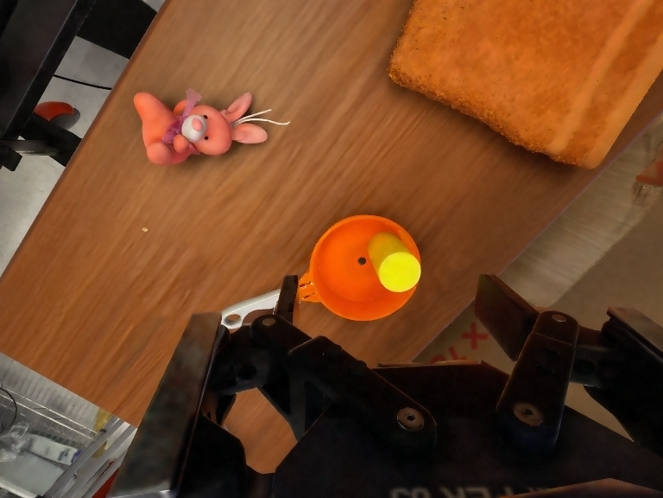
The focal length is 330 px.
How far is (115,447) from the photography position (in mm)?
930

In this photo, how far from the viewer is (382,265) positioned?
0.226 m

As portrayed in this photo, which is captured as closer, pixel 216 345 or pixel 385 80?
pixel 216 345

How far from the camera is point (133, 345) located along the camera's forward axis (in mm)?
313

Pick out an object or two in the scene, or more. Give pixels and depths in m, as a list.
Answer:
- pink plush toy (183, 137): 0.224 m
- yellow cylinder (388, 251): 0.232 m

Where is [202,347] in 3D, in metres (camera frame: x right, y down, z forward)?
(-0.036, 0.028, 0.093)

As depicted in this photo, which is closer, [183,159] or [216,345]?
[216,345]

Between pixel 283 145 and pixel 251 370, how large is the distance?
0.205 meters

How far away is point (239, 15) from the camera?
239 millimetres

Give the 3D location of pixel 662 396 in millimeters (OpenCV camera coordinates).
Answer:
(91, 41, 92)

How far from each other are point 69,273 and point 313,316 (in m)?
0.217

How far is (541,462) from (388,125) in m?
0.241

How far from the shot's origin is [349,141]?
10.46 inches

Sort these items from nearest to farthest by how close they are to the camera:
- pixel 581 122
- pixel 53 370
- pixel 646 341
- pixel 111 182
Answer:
pixel 646 341 → pixel 581 122 → pixel 111 182 → pixel 53 370

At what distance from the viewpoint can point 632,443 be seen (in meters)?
0.073

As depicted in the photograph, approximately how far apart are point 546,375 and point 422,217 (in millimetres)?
212

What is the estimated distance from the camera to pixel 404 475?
0.214 ft

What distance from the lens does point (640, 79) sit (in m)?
0.224
